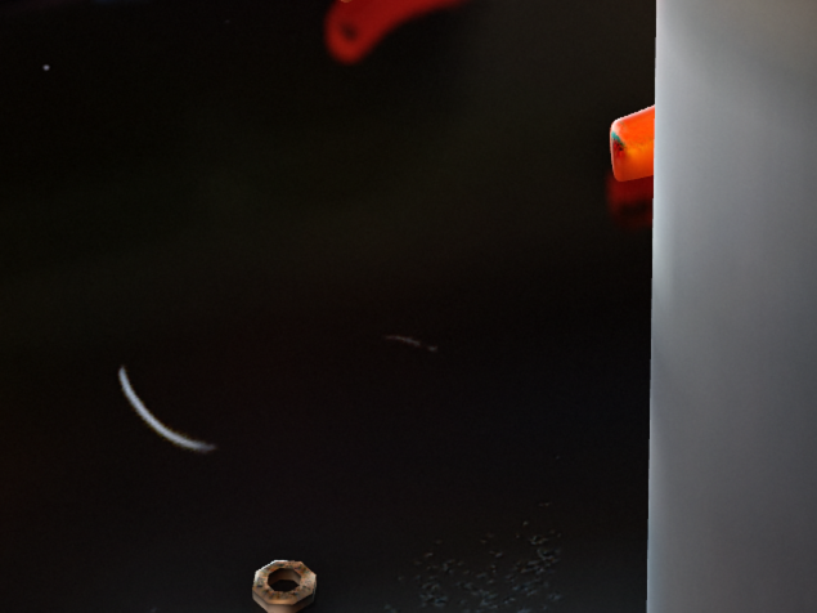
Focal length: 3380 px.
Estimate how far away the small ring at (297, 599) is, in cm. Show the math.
Actual span: about 1.1 cm
Opposite edges: (253, 586), (316, 586)
Apparent span = 316 - 253 = 63 px
Depth = focal length * actual span / apparent span = 3380 * 1.1 / 63 = 59.0 cm
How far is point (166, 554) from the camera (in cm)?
62.6
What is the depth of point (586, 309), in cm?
67.8
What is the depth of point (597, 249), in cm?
69.2
